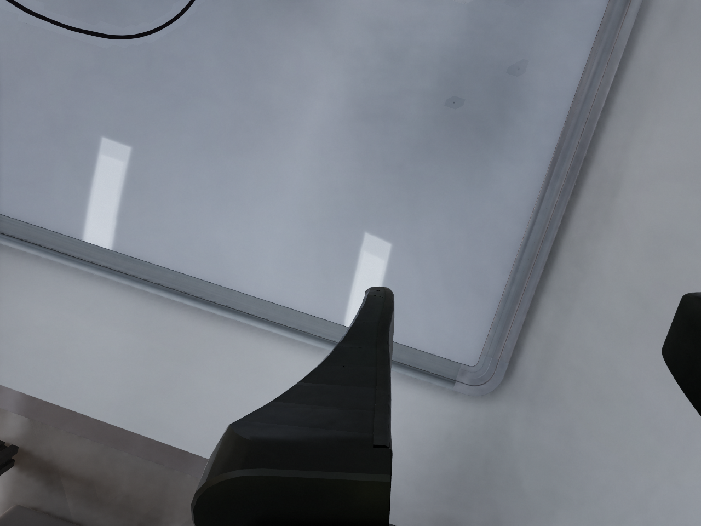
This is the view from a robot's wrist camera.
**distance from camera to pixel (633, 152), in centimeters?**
It's roughly 26 centimetres from the lens.

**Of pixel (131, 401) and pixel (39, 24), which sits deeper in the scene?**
I think pixel (131, 401).

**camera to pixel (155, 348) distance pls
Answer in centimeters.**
That's 28 centimetres.

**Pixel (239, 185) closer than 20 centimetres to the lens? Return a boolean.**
False

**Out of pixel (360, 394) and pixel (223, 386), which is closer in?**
Pixel (360, 394) is nearer the lens.

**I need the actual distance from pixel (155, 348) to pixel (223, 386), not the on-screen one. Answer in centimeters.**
~5 centimetres

